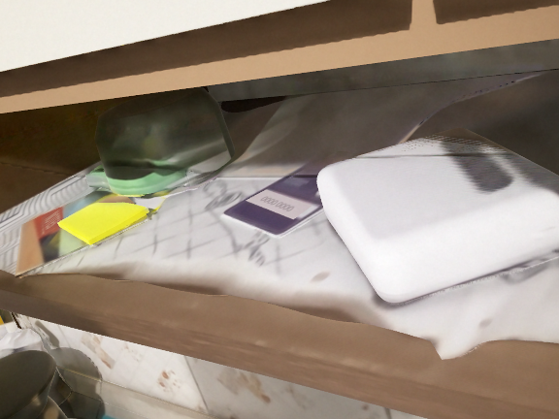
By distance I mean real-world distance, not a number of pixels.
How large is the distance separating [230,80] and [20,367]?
92.4 centimetres

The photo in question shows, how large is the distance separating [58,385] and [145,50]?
1.086m

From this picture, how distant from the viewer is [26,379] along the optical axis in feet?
2.885

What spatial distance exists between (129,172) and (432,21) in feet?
0.826

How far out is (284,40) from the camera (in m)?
0.126

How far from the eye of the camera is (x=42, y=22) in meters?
0.144

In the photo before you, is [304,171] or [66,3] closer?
[66,3]

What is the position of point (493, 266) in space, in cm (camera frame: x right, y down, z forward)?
(7.0, 1.9, 18.0)

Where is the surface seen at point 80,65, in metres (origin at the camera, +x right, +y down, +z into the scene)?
(-0.061, -0.044, 0.167)

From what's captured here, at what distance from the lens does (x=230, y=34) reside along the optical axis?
13.3cm

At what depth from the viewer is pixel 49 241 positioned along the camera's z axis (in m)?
0.318

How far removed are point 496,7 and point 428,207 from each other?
0.289 ft

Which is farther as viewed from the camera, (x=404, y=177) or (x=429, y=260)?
(x=404, y=177)

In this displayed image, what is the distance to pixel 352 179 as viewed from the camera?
214 millimetres

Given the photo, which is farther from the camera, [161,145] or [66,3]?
[161,145]

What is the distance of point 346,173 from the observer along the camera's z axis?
0.725ft

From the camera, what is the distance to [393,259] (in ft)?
0.571
